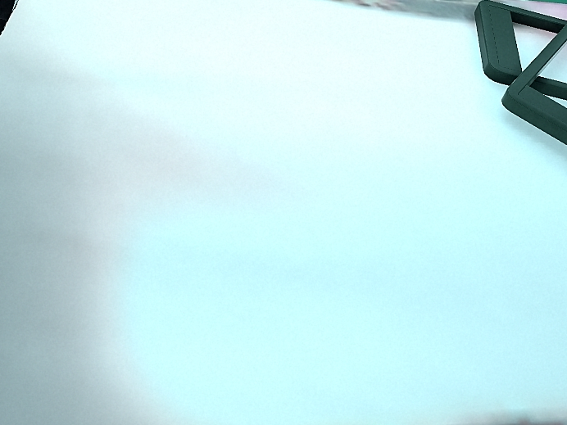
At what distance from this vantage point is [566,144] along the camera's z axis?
1.586 ft

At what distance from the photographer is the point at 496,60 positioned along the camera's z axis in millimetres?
524

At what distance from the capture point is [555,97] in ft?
1.724

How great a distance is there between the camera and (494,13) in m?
0.560

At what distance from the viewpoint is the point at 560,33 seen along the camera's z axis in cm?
54.8

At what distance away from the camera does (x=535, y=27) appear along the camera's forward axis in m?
0.574

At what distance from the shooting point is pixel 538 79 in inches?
20.49

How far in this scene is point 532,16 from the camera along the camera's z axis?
1.869ft

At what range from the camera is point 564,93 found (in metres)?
0.523
